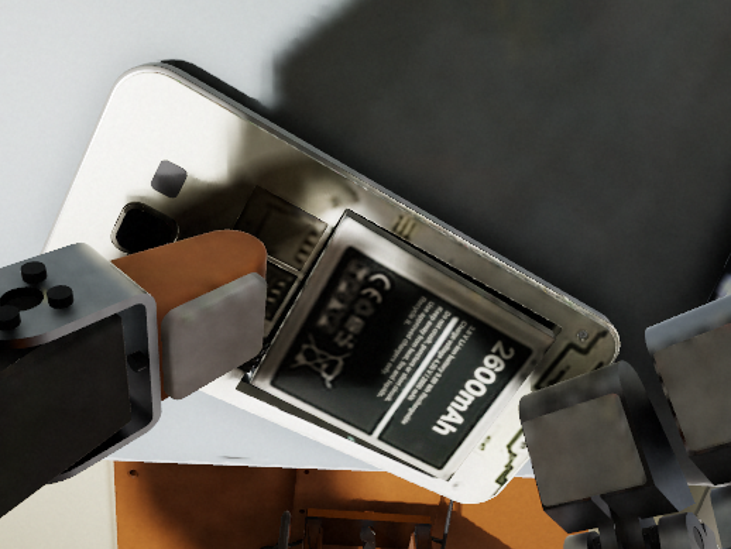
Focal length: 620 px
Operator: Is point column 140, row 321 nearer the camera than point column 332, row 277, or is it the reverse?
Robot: Point column 140, row 321.
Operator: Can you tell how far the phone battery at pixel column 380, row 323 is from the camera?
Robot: 0.159m.
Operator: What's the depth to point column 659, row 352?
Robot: 0.139m.
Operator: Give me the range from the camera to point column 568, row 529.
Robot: 0.153m.
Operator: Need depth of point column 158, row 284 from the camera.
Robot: 0.121m.
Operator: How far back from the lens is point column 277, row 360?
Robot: 0.165m.
